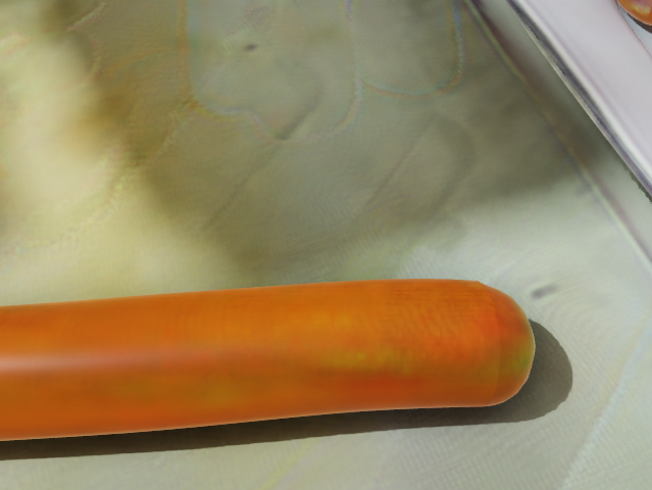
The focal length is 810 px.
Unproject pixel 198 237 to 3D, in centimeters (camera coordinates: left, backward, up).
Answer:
(2.7, -17.2, 0.2)

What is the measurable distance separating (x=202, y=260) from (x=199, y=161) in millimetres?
27

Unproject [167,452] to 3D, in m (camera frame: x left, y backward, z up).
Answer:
(0.028, -0.147, -0.037)

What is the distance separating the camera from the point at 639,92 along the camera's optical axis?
179 mm

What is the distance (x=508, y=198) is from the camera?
179 mm

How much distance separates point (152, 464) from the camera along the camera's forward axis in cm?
14.5

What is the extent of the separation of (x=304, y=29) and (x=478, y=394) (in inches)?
4.44

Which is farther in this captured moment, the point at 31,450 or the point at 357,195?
the point at 357,195

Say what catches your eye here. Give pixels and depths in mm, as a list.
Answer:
- orange sausage (0, 372): 133 mm

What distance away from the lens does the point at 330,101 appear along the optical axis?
0.195m

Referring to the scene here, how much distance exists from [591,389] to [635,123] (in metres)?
0.059

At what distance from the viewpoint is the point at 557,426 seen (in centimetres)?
14.9

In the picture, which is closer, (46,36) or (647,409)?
(647,409)

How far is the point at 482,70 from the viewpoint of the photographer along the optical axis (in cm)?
20.1

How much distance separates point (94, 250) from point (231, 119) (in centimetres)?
4.5

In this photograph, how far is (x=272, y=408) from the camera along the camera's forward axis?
0.137m

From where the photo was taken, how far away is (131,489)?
14.3 centimetres

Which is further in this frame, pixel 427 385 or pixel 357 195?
pixel 357 195
